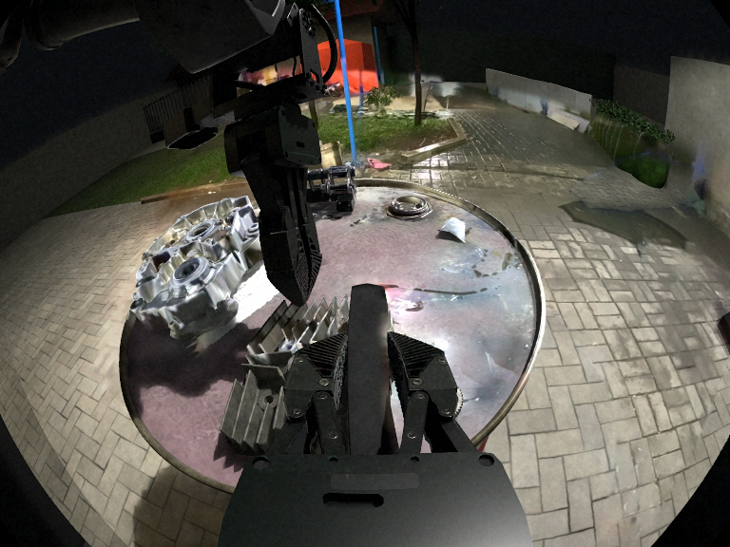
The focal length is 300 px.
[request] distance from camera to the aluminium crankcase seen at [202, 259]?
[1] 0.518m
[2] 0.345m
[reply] [2] 0.345m
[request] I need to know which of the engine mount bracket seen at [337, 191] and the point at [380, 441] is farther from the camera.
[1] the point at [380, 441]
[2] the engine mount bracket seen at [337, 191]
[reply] [2] the engine mount bracket seen at [337, 191]
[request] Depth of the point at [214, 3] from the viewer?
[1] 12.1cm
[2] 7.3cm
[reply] [1] 12.1cm
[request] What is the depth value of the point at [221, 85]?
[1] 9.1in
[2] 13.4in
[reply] [1] 9.1in
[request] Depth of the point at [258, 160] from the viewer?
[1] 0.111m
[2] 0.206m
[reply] [2] 0.206m
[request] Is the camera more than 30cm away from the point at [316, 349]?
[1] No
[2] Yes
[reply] [1] No
